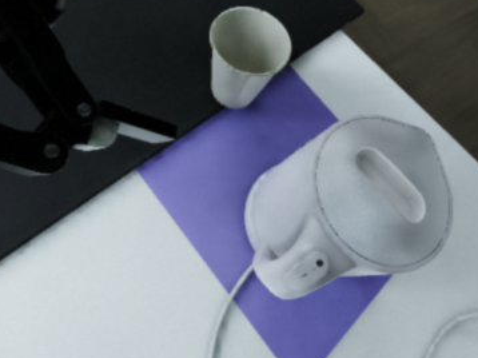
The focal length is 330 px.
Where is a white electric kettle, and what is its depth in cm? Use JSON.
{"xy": [341, 202], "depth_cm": 23.1}
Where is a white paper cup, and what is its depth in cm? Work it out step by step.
Position in the image: (253, 46)
Edge pixels: (248, 6), (253, 99)
Size in pixels = √((253 - 248)² + (99 - 6)²) = 93 px
Physical size ≈ 10.8 cm
Depth = focal length × physical size / size in pixels = 330 × 10.8 / 93 = 38.3 cm
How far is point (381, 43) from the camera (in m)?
1.584
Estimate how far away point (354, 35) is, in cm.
156.3
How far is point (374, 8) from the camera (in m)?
1.666
